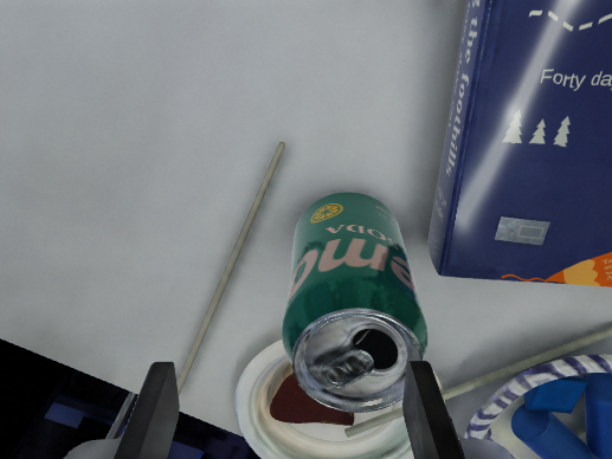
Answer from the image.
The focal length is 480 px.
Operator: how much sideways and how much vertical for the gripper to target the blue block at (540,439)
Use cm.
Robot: Right: 16.9 cm, down: 16.4 cm.
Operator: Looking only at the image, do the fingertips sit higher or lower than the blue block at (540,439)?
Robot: Higher.
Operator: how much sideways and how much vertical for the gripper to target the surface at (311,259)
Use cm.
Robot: Right: 0.8 cm, up: 0.0 cm.
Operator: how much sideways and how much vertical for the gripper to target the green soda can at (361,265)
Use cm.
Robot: Right: 2.9 cm, up: 0.5 cm.
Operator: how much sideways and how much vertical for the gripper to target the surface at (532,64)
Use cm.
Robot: Right: 10.7 cm, up: 8.3 cm.
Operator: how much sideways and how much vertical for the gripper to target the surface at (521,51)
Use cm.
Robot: Right: 10.1 cm, up: 8.8 cm.
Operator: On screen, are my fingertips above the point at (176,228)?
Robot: No.
